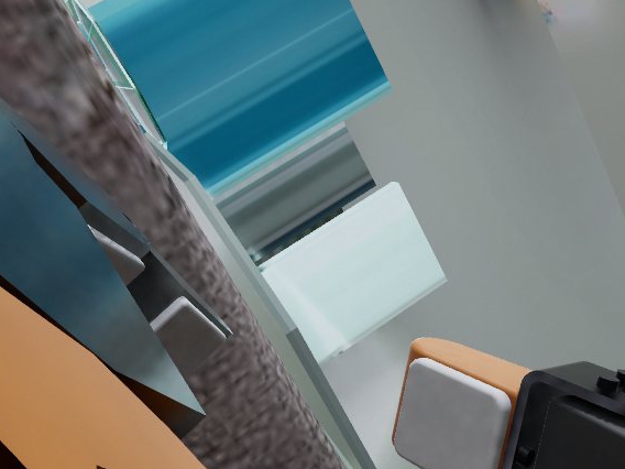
The distance between the lens and the spot at (41, 265) is 3 cm.
Of the spot at (134, 356) and the spot at (185, 210), the one nearer the lens is the spot at (134, 356).
The picture puts the spot at (355, 450) at a depth of 18 cm.
Measured from the camera, the spot at (17, 274) is 3 cm away.
